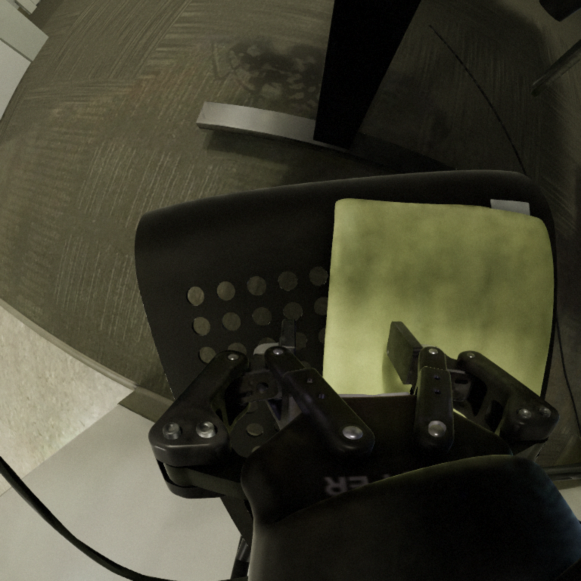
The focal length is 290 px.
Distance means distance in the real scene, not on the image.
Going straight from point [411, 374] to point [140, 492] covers 48cm.
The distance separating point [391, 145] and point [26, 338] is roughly 119cm.
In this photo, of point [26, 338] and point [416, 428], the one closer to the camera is point [416, 428].
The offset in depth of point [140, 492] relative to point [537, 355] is 17cm.
